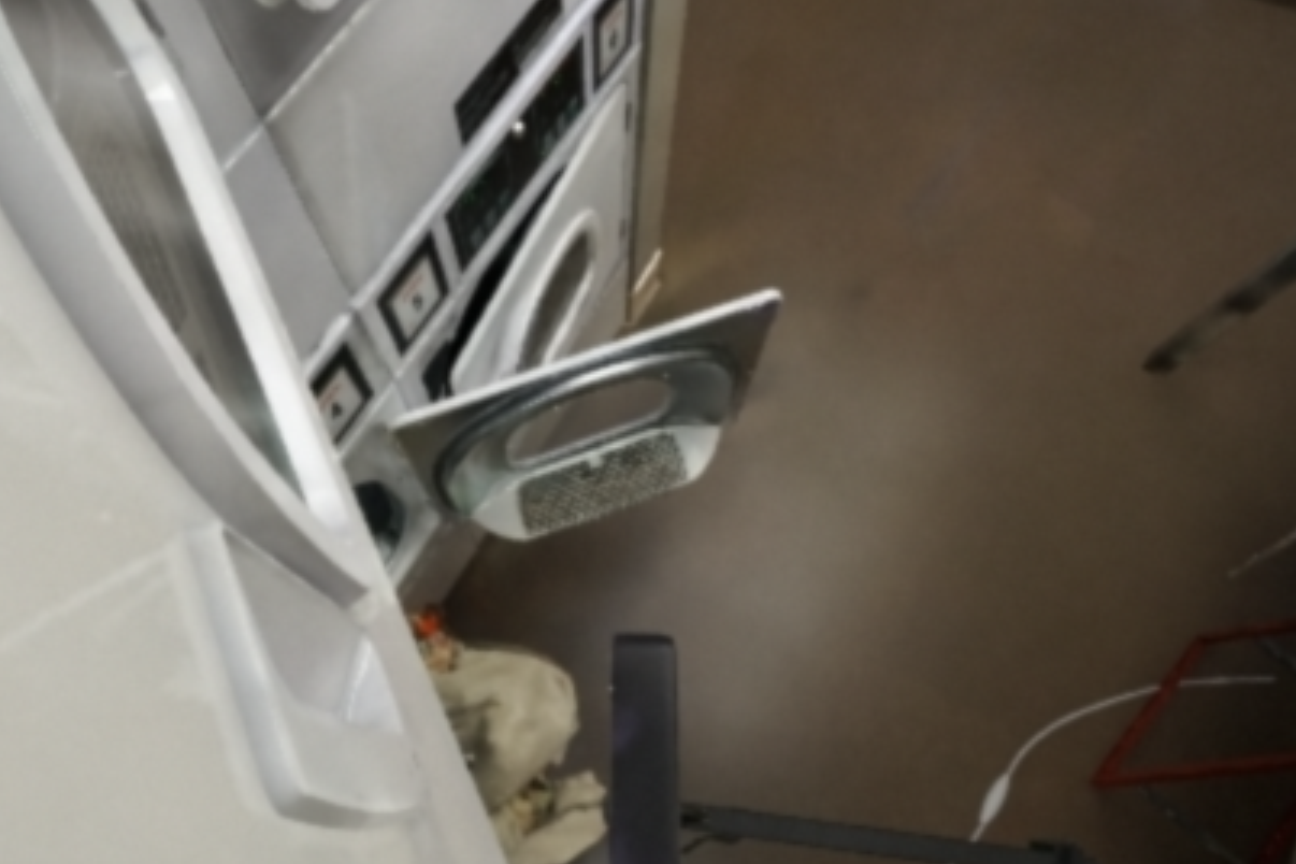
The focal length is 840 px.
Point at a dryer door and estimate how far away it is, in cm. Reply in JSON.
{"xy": [701, 356], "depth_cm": 124.7}
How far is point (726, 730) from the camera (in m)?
1.842
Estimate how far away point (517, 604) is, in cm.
195.7
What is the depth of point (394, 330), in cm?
107.3
